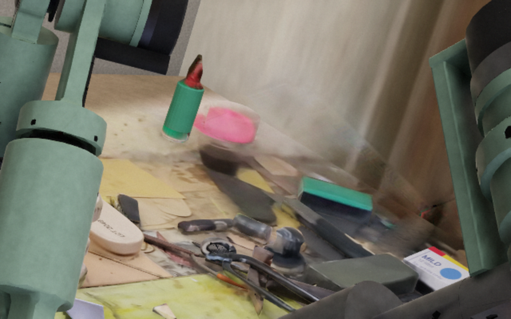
Query: Quick check: width of the green glue bottle at pixel (178, 114)? Roughly is fine. Use a full sentence.
Result: Measured across, the green glue bottle at pixel (178, 114) comes to 4cm.
Query: What's the physical length of the green glue bottle at pixel (178, 114)? Roughly is fine. Use a full sentence.
Result: Tip to tip, the green glue bottle at pixel (178, 114) measures about 12cm.
Query: i need the depth for the teal box
Roughly is fine. Use a full sentence.
Result: In this image, the depth of the teal box is roughly 227cm.
